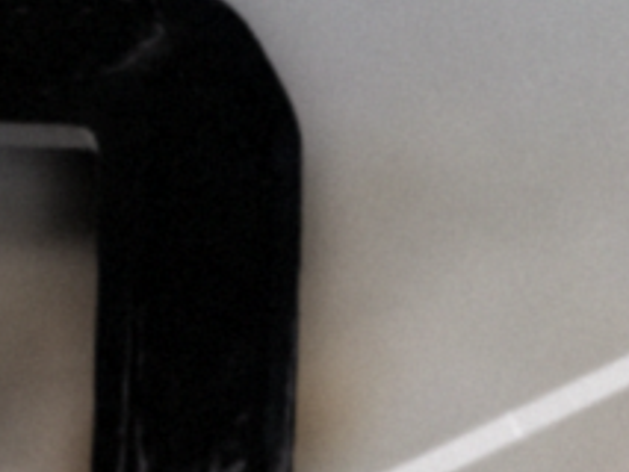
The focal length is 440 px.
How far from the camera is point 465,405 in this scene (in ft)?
0.412

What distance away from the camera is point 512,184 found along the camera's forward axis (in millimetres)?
132

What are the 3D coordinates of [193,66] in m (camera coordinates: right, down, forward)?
(-0.030, -0.037, 0.100)

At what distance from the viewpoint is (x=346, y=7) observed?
12.3 centimetres

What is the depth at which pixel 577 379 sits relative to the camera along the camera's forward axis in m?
0.134

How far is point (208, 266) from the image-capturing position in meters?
0.098

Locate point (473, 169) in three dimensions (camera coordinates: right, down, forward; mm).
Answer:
(34, -14, 129)

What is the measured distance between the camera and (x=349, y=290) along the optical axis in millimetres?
119

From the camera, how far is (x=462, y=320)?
0.127m

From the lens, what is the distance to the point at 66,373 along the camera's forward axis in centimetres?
9.7

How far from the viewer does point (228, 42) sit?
3.92 inches

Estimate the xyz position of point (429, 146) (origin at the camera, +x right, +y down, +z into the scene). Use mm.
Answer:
(23, -20, 127)
